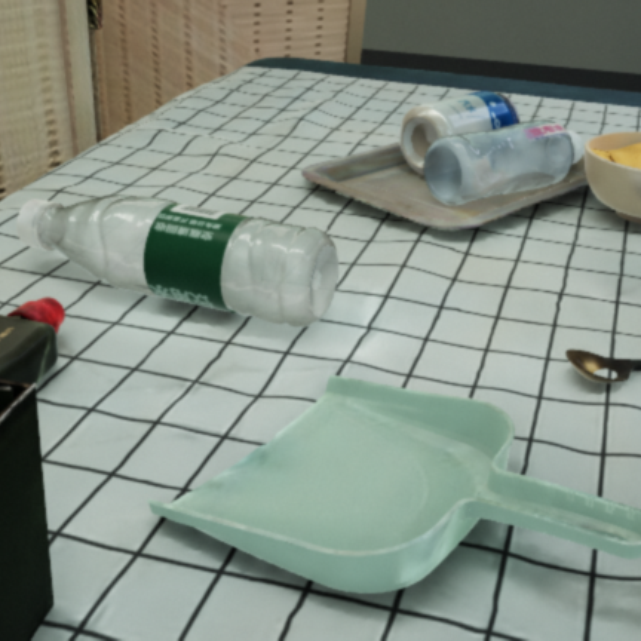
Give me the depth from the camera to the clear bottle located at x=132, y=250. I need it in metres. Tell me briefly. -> Estimated at 0.600 m.
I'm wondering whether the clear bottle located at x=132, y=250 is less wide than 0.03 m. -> no
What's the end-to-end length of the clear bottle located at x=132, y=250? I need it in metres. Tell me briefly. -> It's 0.203 m long.
